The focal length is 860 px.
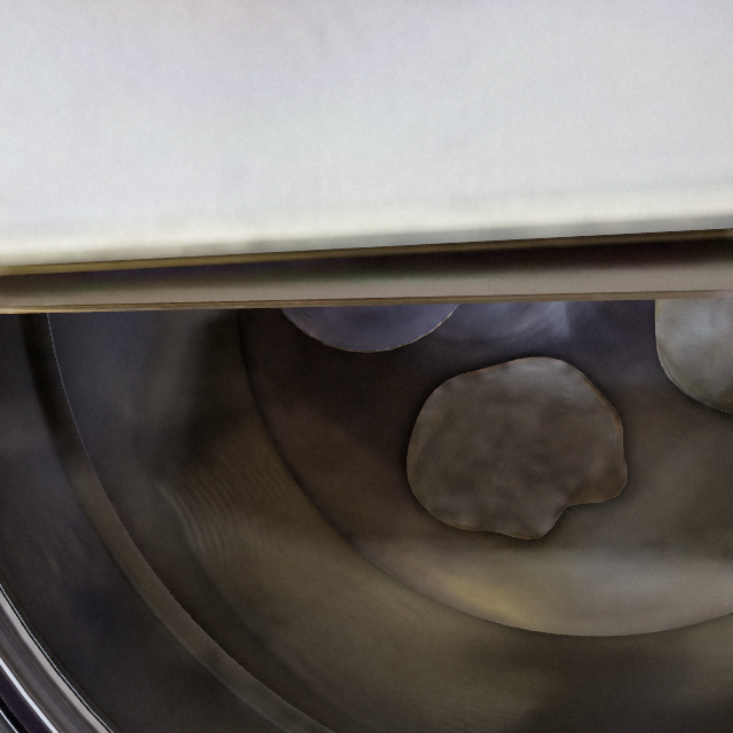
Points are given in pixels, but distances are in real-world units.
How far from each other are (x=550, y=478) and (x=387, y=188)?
0.381 meters

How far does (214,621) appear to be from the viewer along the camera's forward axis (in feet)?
1.211

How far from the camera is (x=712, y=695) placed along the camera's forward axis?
16.50 inches

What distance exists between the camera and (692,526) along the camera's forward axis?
0.546m

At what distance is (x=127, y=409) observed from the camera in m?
0.425

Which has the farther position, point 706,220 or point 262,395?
point 262,395

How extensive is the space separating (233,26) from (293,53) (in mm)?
17

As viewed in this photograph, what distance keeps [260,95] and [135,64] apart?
34 mm

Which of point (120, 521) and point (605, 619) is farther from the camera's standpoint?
point (605, 619)

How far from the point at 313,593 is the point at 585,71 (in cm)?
34.4

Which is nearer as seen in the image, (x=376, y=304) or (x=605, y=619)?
(x=376, y=304)

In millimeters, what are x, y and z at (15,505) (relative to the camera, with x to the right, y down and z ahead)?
(-126, 50, 310)

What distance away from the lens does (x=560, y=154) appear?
19.3 centimetres

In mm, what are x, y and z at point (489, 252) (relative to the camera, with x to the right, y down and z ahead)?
(30, -28, 209)

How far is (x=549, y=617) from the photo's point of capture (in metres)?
0.561

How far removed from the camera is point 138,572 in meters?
0.347

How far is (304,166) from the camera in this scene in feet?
0.675
